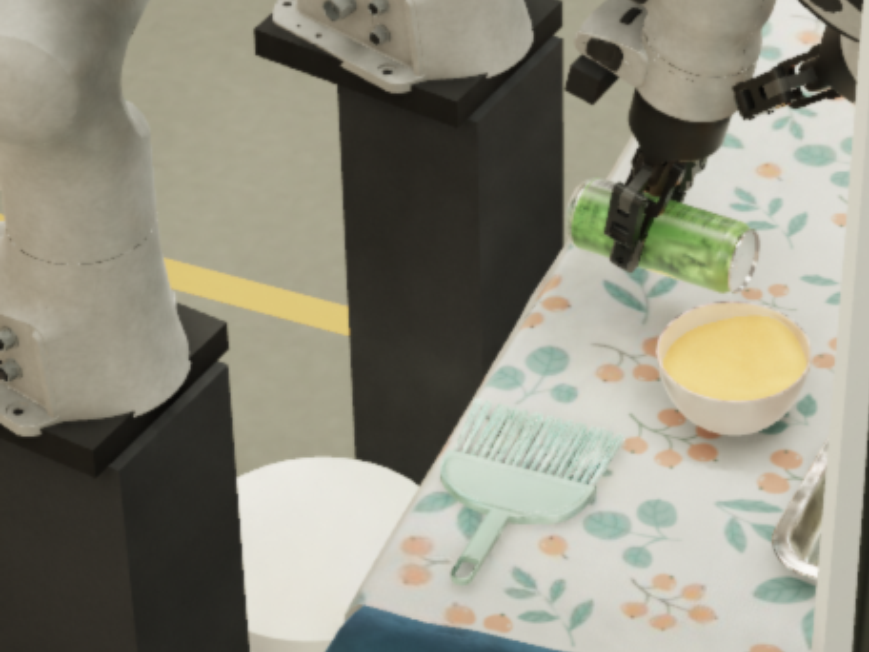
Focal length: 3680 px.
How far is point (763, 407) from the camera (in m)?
2.72
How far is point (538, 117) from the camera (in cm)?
317.2
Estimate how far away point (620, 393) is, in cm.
280.0
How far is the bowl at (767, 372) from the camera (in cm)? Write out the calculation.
Real span ≈ 11.3 cm
Edges: (659, 367), (809, 367)
Span in pixels = 809 − 659 = 150 px
Distance from the camera = focal length × real span ÷ span in pixels = 3680 × 11.3 ÷ 150 = 277.2 cm
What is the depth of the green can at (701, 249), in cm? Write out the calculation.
Real span ≈ 5.6 cm
Edges: (691, 284), (713, 213)
Span in pixels = √((713 − 691)² + (284 − 213)²) = 74 px
Distance from the camera = focal length × real span ÷ span in pixels = 3680 × 5.6 ÷ 74 = 278.5 cm
